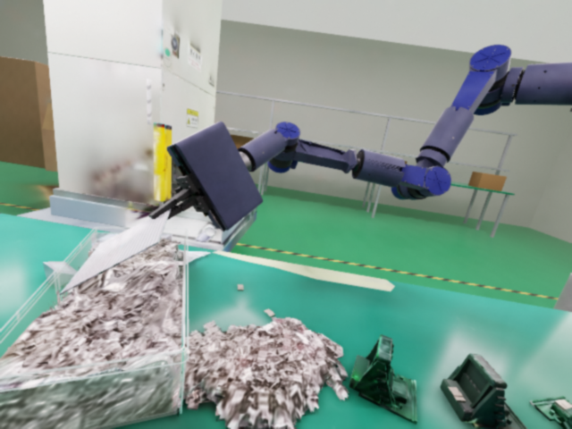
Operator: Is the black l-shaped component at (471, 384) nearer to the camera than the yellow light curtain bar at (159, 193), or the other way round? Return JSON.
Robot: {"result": "black l-shaped component"}
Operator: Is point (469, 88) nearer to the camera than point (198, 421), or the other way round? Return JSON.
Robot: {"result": "point (198, 421)"}
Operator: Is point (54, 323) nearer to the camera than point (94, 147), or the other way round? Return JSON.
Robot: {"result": "point (54, 323)"}
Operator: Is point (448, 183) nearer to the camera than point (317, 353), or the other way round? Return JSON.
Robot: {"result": "point (317, 353)"}
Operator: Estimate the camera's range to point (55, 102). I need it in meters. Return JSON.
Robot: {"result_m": 0.640}
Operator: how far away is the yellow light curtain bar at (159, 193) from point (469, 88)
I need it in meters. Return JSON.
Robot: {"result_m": 0.816}
